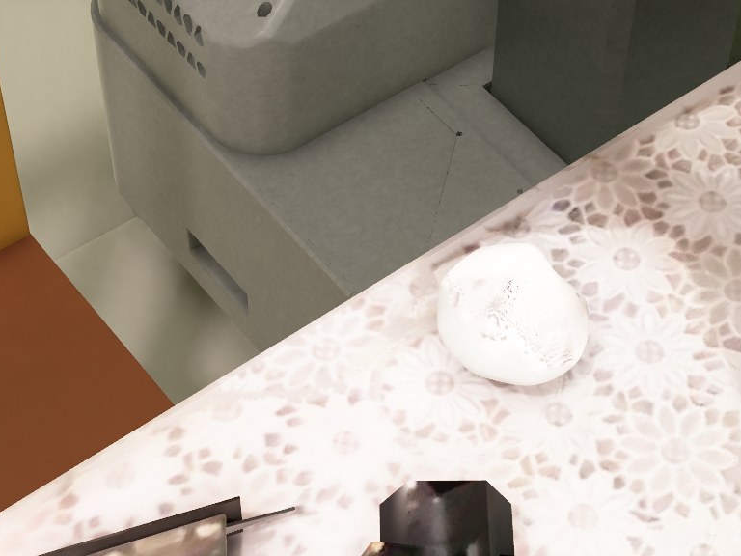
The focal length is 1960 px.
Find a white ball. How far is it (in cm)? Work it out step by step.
Location: (520, 294)
Edges: (458, 263), (563, 373)
Size in pixels = sqrt((563 - 458)^2 + (373 - 263)^2) = 152 px
Real size ≈ 4.7 cm
Distance from the camera = focal length * real size / size in pixels = 1960 * 4.7 / 152 = 60.6 cm
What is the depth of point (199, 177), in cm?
138.3
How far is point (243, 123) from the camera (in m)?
1.31
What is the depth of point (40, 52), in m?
1.75
